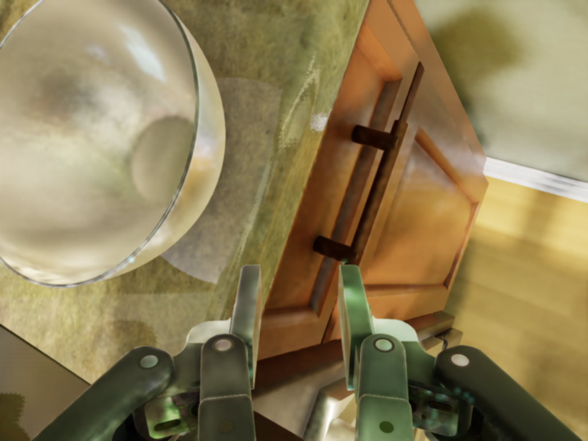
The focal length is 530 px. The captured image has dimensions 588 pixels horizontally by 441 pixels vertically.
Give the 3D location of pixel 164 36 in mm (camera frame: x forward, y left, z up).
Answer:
(226, 56, 79)

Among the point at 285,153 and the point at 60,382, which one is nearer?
the point at 285,153

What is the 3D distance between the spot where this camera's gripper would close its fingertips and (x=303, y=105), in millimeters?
89

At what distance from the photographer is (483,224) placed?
106.0cm

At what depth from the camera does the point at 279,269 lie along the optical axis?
34.0cm

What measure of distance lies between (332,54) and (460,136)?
1.424 ft

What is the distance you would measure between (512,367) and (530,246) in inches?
9.26

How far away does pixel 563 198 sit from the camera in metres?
1.003

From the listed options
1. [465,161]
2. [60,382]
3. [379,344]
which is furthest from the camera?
[465,161]

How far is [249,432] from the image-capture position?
0.357 ft

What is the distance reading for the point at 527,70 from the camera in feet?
1.697

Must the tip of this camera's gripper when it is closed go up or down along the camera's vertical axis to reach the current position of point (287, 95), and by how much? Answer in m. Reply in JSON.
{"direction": "up", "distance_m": 0.079}

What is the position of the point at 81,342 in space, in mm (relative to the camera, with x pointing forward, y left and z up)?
(268, 108, -62)

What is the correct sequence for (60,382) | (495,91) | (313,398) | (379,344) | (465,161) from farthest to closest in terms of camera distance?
(465,161), (495,91), (313,398), (60,382), (379,344)

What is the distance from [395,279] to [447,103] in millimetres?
214

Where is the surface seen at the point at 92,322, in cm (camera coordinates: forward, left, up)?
(26.6, 10.2, -5.1)

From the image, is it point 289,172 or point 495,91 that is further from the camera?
point 495,91

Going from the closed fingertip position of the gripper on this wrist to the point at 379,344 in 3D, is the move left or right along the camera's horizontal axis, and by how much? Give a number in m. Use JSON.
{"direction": "right", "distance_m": 0.020}

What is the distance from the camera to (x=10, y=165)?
24.0 centimetres

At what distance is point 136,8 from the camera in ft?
0.713

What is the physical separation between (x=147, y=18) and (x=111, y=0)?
0.015 m

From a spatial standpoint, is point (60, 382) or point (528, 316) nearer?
point (60, 382)

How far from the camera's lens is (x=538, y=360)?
3.254ft

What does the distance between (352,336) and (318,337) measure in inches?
11.19

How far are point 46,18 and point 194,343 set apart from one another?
0.163 metres

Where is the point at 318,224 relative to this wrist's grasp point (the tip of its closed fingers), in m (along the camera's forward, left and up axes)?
(0.173, -0.014, 0.020)

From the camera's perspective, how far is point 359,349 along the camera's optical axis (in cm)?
14.4
